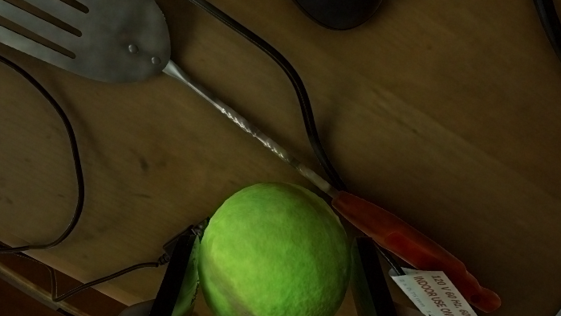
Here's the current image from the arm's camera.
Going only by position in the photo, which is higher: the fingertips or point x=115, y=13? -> point x=115, y=13
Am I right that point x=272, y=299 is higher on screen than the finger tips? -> no
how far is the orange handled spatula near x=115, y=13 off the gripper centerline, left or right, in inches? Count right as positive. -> -2.9
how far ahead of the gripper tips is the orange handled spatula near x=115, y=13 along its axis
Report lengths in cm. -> 7.0
